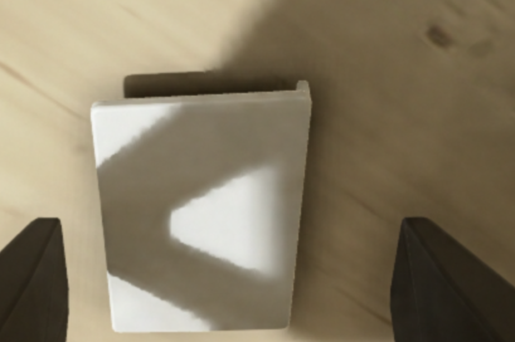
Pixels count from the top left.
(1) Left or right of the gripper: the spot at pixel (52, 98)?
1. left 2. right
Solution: 1. left
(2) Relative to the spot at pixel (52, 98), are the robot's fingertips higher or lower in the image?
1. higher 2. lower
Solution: 2. lower
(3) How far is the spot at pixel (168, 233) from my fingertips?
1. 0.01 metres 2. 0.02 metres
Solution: 1. 0.01 metres
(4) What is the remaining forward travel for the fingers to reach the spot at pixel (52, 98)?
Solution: 0.01 metres
